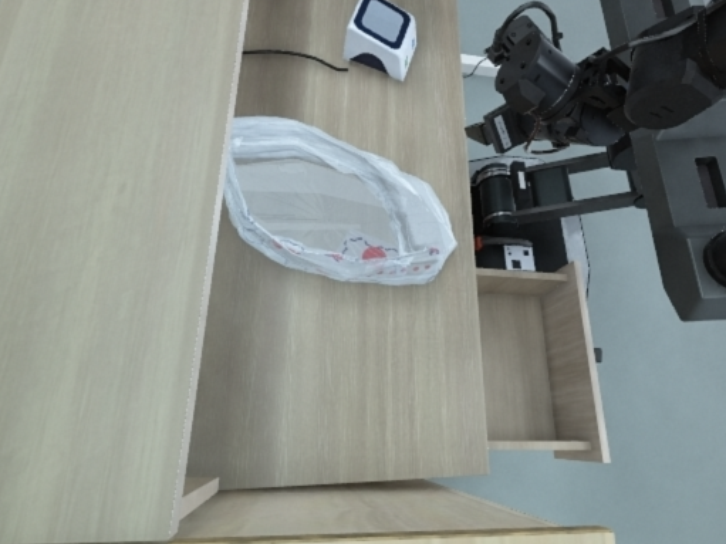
Please report the distance between the lens and the white block seen at x=380, y=30.
Answer: approx. 72.6 cm
Which one is more distant from the lens: the white shopping bag seen at x=303, y=196 or the spot at x=166, y=166?
Answer: the white shopping bag seen at x=303, y=196
Depth reading at the spot at x=166, y=460?
Answer: approx. 29.5 cm
Is the spot at x=223, y=63 in front of the spot at x=701, y=198, as seen from the camera? Yes or no?
Answer: yes
